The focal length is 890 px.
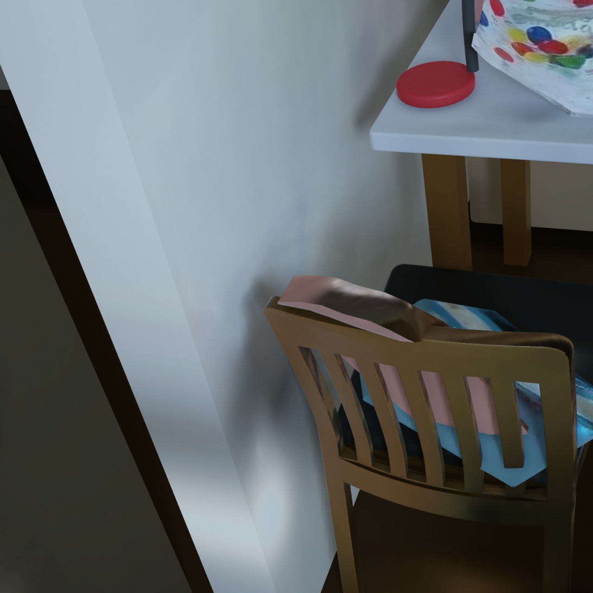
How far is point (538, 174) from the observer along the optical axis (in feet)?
7.113

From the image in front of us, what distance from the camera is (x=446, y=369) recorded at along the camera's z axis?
1001 millimetres

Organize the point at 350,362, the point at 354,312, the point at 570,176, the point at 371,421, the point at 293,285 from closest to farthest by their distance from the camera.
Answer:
the point at 354,312
the point at 293,285
the point at 350,362
the point at 371,421
the point at 570,176

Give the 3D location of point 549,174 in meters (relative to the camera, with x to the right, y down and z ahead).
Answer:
(0.610, -0.293, 2.159)

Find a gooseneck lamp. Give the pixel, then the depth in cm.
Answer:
[448, 79], 138.7 cm

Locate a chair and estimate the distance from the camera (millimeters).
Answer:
(454,358), 970 millimeters

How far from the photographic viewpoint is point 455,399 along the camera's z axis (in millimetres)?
1059

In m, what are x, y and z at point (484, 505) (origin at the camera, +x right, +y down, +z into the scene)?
(0.254, 0.281, 1.207)

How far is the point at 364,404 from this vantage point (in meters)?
1.339

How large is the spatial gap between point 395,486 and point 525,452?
0.197 m

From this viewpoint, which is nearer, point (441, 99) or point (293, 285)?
point (293, 285)

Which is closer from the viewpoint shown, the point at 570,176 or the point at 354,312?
the point at 354,312

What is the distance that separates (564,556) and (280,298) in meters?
0.553

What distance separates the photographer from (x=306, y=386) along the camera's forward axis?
3.959ft

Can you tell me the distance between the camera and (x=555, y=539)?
1215mm

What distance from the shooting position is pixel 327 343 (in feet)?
3.464

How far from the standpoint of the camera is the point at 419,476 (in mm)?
1243

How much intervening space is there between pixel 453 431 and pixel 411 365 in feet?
0.707

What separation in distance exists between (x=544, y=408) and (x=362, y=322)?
25.0 cm
